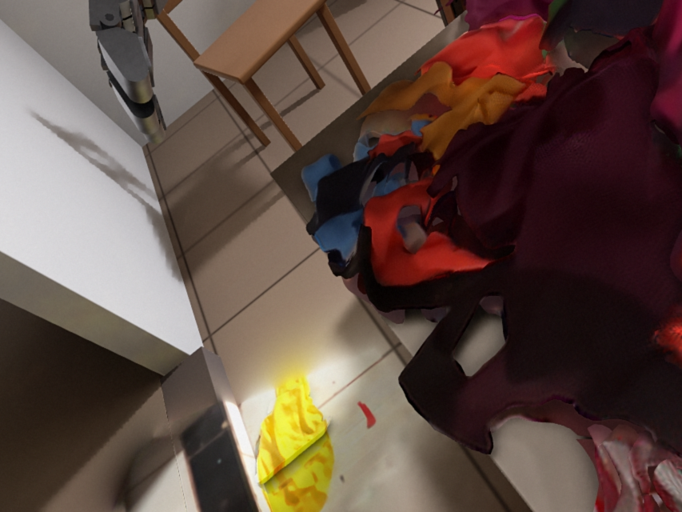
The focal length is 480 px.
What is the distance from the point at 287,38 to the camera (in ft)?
5.038

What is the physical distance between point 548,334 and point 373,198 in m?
0.159

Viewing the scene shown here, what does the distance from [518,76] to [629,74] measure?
111 mm

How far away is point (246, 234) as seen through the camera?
1.813 meters

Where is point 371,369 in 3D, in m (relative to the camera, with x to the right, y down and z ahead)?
(0.080, 0.295, 1.243)

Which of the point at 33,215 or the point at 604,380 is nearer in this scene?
the point at 604,380

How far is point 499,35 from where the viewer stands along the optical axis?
38.4cm

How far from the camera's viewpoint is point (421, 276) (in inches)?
11.79

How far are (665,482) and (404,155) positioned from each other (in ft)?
0.823

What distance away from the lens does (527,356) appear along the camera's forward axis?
0.779 feet

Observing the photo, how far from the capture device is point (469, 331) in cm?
27.1

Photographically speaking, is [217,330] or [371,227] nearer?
[371,227]

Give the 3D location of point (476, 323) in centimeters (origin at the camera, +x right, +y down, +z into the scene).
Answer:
(7.8, 3.9, 27.1)

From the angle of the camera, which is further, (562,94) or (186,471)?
(186,471)

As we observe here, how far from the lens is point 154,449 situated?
1.328 m

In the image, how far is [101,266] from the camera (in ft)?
4.533

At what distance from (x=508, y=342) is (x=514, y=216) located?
0.072m
